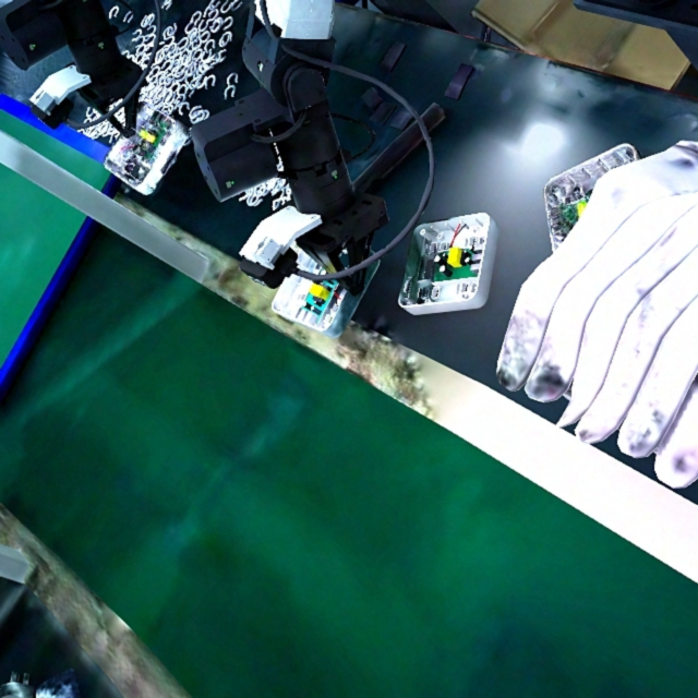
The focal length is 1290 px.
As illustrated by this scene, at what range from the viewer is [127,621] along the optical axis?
1.428m

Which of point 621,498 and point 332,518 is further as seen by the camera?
point 332,518

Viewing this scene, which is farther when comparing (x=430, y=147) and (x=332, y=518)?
(x=332, y=518)

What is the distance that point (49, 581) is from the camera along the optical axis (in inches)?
60.26

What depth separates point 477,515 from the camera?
3.903 ft

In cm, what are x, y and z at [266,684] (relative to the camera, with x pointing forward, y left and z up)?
(126.8, 8.1, -32.9)

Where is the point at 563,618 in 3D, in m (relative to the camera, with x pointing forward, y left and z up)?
(1.093, -0.181, -0.228)

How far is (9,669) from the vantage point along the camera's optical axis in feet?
4.984

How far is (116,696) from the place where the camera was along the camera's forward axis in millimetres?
1389

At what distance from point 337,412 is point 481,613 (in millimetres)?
296

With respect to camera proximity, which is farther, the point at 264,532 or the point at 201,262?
the point at 201,262

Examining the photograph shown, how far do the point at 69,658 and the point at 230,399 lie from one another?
1.130 ft

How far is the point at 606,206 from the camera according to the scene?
1049 mm

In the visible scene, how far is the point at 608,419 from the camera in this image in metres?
0.984

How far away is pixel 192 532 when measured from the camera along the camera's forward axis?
4.652 ft

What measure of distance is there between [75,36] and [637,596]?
0.942m

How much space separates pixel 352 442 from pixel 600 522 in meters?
0.310

